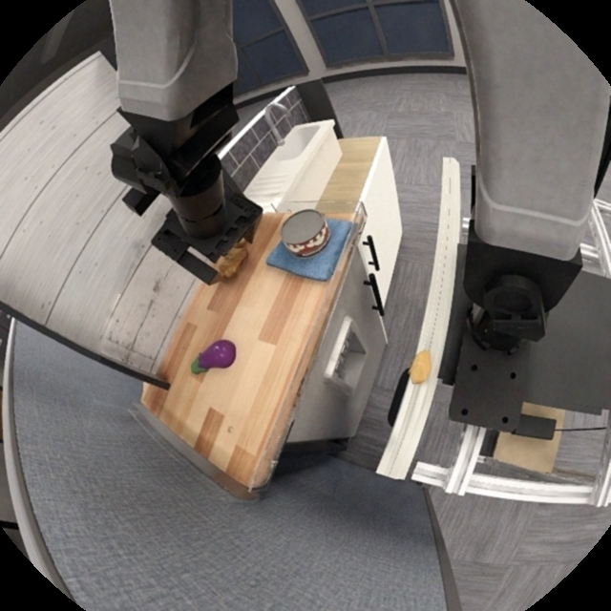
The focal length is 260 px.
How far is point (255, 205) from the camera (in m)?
0.327
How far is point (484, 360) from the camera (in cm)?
18.9
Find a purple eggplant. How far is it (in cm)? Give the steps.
Location: (218, 352)
Edges: (210, 344), (215, 368)
Size in pixels = √((215 − 210)² + (368 − 344)²) = 25 px
Physical size ≈ 3.3 cm
Depth = focal length × physical size / size in pixels = 260 × 3.3 / 25 = 34.3 cm
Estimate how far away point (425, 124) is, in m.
1.367
